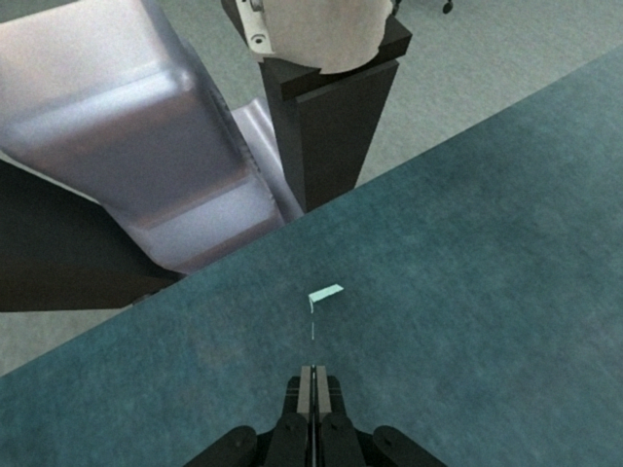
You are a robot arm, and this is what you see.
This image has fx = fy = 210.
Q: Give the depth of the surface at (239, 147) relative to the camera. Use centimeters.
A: around 35.8 centimeters
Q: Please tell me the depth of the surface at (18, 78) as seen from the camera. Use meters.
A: around 0.207 meters
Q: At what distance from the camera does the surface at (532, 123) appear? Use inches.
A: around 8.8 inches
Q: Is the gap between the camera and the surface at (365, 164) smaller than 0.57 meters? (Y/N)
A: N
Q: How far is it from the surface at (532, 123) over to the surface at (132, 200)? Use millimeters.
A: around 511 millimeters
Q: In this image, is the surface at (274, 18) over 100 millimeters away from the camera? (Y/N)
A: Y
